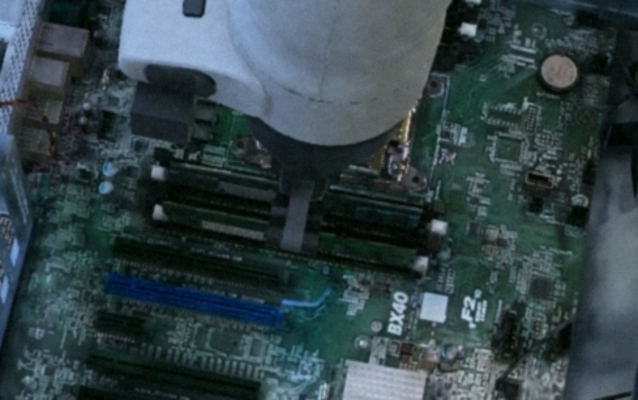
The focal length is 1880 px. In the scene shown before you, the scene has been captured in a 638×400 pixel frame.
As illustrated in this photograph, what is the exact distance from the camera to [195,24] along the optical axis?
77.5cm

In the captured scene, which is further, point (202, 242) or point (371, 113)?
point (202, 242)

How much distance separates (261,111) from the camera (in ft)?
2.557

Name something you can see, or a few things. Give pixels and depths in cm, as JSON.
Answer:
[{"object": "green ram stick", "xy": [266, 186], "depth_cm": 97.1}]

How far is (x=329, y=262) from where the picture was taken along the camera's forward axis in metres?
0.988

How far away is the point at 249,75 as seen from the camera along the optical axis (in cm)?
76.2

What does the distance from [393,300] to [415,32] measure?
0.988 ft

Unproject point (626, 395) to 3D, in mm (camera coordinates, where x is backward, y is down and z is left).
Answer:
(-960, 100, -158)

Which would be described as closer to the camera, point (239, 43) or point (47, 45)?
point (239, 43)

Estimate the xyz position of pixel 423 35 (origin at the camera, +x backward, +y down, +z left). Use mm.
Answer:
(-736, -64, -41)

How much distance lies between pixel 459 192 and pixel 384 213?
0.054 meters

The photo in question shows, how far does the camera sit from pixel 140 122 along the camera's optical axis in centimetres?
80.1

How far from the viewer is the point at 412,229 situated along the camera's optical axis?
39.01 inches

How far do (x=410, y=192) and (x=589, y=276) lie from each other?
0.348ft

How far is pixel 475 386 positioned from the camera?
0.970m

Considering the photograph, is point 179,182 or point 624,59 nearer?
point 179,182

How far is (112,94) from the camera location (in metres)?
1.014

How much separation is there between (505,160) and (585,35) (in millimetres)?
89
